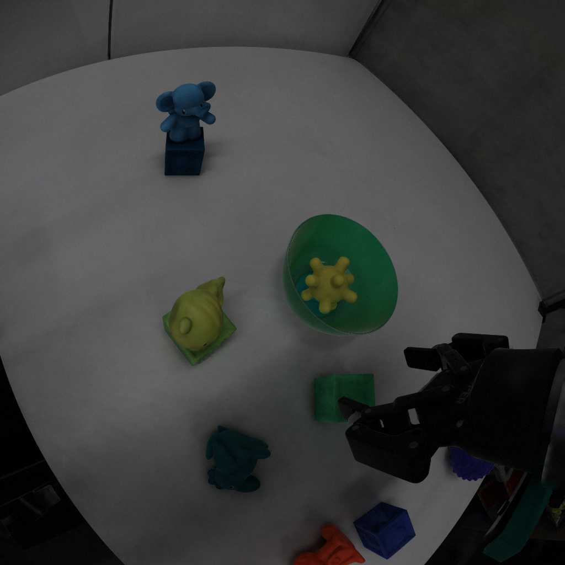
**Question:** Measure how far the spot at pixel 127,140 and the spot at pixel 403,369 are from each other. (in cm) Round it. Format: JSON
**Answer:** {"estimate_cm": 57}

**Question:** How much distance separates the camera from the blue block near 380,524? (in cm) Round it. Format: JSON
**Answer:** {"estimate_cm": 25}

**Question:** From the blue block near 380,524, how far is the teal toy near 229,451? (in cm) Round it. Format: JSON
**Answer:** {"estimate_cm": 22}

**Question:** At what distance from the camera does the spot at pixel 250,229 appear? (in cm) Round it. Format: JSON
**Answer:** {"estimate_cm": 40}

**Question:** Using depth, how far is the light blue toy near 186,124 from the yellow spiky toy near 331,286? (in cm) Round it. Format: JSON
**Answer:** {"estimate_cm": 28}

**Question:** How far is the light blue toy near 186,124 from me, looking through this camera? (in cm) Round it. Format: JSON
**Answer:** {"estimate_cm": 32}

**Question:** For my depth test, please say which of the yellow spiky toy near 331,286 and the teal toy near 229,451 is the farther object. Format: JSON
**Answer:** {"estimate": "yellow spiky toy"}

